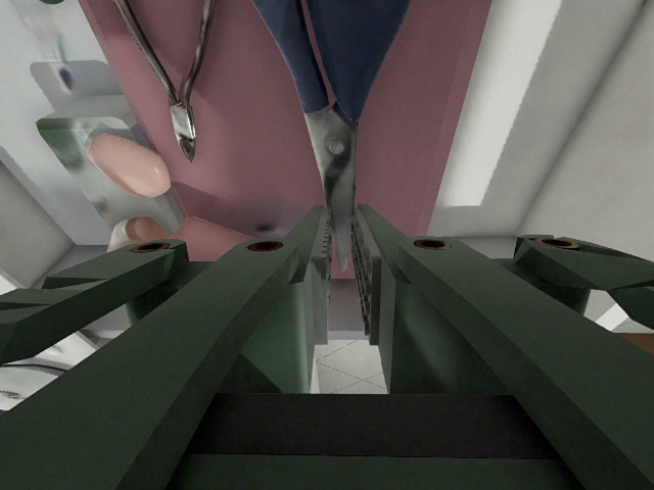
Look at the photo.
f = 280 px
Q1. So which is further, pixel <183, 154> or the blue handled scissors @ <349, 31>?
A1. pixel <183, 154>

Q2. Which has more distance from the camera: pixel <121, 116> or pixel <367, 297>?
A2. pixel <121, 116>

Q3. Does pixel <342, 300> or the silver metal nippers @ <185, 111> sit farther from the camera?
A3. pixel <342, 300>

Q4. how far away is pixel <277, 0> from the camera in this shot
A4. around 73 millimetres

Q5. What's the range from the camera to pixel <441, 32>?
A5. around 106 millimetres

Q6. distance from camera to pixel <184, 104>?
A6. around 123 millimetres

